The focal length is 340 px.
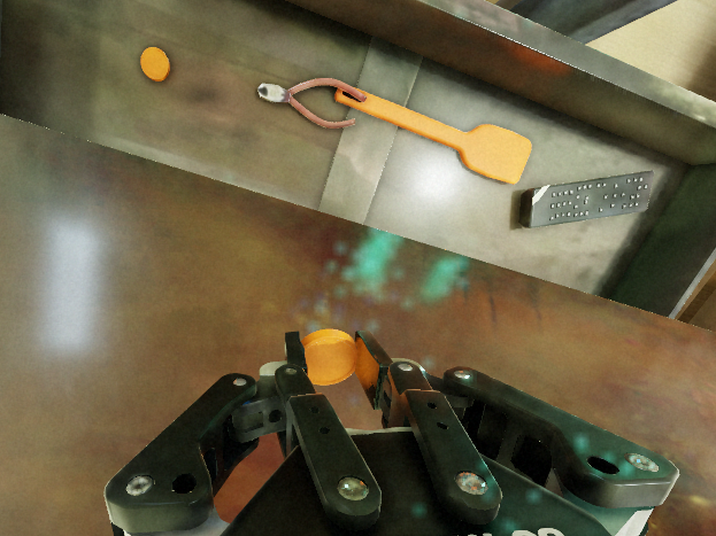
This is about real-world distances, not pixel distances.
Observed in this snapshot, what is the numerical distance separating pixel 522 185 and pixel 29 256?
57.5cm

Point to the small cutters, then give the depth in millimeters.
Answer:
(270, 90), 435 millimeters

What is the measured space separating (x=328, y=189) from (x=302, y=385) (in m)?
0.395

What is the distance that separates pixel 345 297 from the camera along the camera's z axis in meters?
0.305

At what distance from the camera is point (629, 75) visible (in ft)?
1.552

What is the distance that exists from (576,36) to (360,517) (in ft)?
2.624

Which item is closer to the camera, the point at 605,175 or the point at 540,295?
the point at 540,295

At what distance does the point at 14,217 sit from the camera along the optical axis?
216 mm

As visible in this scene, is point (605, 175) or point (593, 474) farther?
point (605, 175)

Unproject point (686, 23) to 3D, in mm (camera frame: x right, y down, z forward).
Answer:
(858, -633, 1365)

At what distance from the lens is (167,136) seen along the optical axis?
0.413 metres

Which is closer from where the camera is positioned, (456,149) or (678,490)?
(678,490)

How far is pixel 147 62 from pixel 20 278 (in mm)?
309

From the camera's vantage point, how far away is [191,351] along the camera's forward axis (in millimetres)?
220

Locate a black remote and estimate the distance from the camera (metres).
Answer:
[607,196], 0.565 metres

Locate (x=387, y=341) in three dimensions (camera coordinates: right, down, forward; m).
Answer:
(0.018, 0.071, 0.299)

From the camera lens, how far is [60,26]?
0.367 meters

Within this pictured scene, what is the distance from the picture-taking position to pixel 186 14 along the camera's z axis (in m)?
0.407

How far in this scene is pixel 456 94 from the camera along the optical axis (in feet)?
1.680
